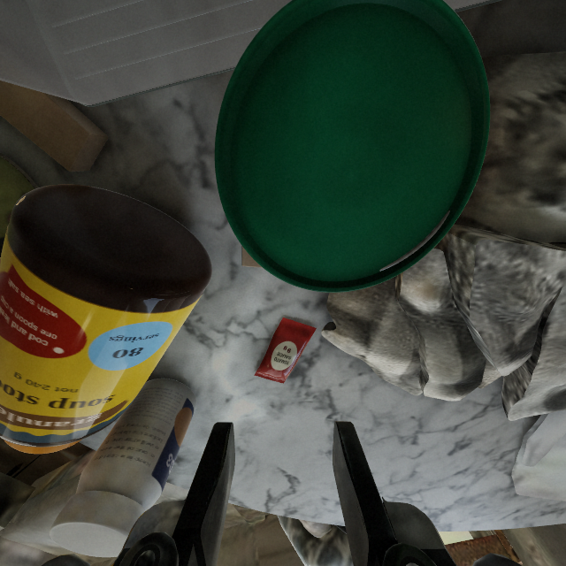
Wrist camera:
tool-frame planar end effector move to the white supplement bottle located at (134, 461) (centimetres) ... 9.4 to the left, 6.4 down
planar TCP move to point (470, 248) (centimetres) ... 7.1 to the right, 7.3 up
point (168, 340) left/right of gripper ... left
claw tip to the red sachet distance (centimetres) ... 9.1
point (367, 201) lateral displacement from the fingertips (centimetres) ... 2.9 to the right
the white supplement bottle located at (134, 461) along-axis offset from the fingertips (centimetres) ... 4.5
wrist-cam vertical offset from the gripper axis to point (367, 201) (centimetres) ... 8.9 up
